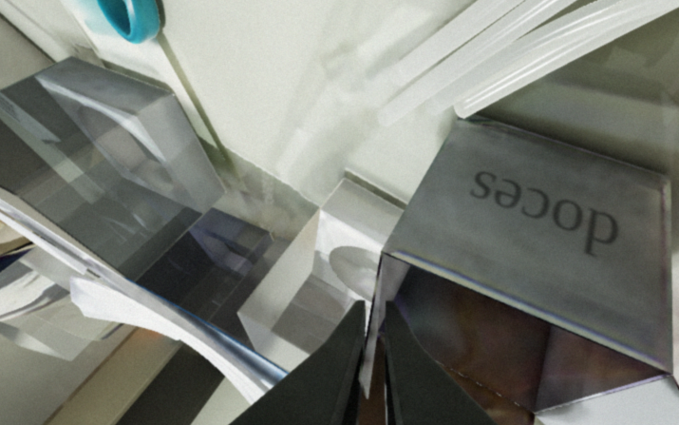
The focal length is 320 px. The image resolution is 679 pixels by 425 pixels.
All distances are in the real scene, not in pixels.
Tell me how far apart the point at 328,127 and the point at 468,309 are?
4.49 inches

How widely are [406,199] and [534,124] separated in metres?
0.08

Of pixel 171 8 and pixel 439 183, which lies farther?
pixel 171 8

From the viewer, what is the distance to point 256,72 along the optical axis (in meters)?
0.17

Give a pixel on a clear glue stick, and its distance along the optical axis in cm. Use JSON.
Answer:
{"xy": [452, 33], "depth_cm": 10.0}

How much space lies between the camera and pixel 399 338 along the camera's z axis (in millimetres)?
78

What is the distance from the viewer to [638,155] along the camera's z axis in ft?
0.33

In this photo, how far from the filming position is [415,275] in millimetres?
156

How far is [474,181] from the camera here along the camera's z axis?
0.10m

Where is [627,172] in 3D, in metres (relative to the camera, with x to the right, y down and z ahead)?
(0.098, -0.013, 0.098)

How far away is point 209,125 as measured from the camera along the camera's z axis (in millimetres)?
233

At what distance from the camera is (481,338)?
13.4cm

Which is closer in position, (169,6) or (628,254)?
(628,254)

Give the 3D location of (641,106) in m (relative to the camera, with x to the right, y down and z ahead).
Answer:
(0.094, -0.033, 0.091)

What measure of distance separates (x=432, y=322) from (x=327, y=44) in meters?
0.13

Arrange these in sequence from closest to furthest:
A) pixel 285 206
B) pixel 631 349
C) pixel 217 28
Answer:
pixel 631 349 → pixel 217 28 → pixel 285 206

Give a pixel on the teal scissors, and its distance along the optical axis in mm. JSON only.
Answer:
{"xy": [142, 25], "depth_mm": 172}

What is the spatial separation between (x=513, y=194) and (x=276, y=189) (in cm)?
18.0

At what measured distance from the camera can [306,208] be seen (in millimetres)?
244
